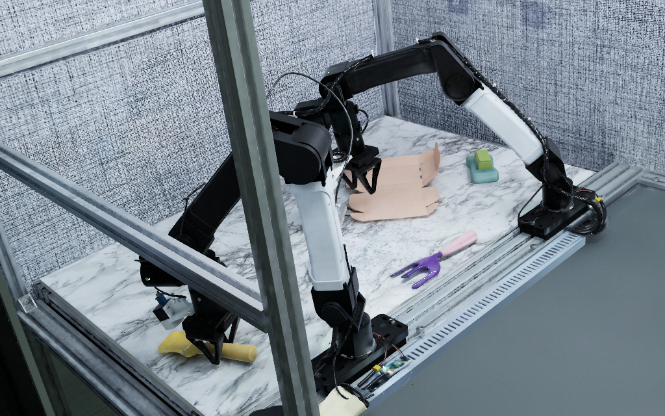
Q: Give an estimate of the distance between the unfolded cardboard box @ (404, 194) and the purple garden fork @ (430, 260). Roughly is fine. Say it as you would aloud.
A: Thirty-three centimetres
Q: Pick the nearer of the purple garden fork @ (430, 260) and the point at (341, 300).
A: The point at (341, 300)
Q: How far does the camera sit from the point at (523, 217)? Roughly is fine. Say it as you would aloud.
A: One hundred sixty-six centimetres
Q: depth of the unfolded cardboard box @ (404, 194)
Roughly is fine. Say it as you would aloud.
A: One hundred eighty-seven centimetres
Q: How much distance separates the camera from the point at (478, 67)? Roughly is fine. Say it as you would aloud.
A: Two hundred ten centimetres
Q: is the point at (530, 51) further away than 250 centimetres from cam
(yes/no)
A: No
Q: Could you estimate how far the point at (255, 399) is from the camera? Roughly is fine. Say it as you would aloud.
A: One hundred thirty centimetres
